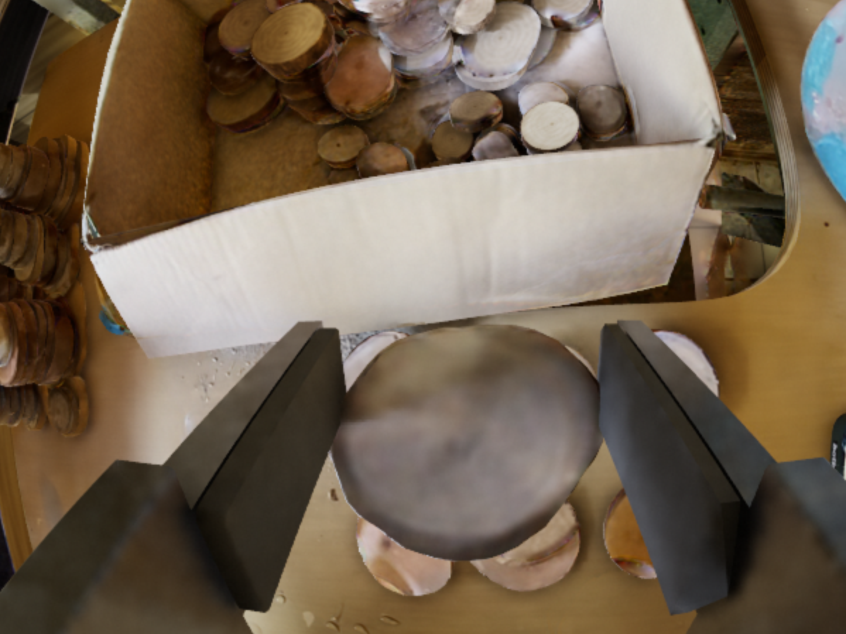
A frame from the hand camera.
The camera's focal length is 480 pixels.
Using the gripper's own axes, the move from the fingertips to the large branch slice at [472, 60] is zero centimetres right, ten centimetres up and thirty-two centimetres forward.
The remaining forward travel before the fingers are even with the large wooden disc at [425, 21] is thirty-two centimetres.
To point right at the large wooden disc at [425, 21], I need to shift three centimetres left and fourteen centimetres up.
